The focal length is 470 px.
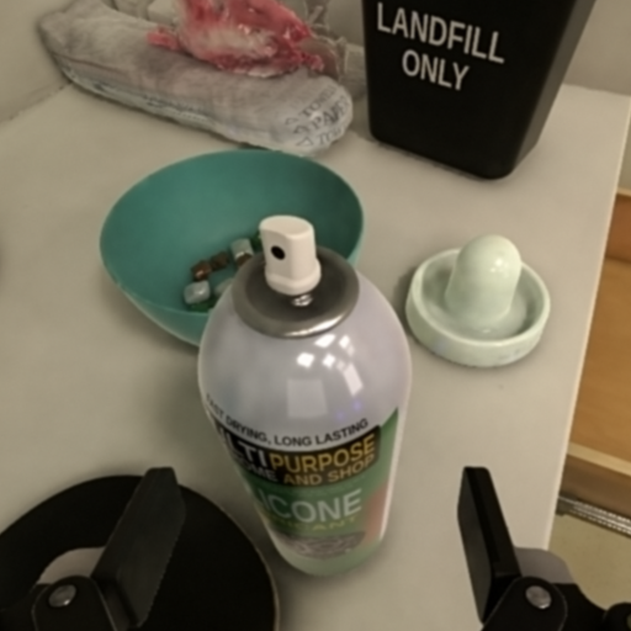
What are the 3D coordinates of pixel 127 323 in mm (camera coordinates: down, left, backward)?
(13, 134, -362)

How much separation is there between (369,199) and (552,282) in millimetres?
181

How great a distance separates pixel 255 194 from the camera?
40.2cm

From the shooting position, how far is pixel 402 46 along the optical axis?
43.1 cm

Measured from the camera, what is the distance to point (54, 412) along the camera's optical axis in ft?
1.025

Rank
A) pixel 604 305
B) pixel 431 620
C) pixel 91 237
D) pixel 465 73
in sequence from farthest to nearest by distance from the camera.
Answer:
pixel 604 305 → pixel 91 237 → pixel 465 73 → pixel 431 620

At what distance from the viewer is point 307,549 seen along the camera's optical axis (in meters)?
0.187

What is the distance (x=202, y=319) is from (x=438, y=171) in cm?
30.7

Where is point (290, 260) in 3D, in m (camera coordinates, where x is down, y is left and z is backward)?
(-0.010, 0.004, -0.108)

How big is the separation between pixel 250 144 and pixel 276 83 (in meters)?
0.062

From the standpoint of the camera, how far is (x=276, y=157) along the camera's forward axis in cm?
38.2

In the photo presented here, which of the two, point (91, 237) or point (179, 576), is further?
point (91, 237)

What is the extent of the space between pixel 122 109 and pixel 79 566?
57.5cm

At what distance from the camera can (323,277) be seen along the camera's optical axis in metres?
0.124

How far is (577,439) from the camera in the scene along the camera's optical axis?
0.436m

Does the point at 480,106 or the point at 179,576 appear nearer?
the point at 179,576

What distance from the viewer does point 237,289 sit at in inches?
4.74
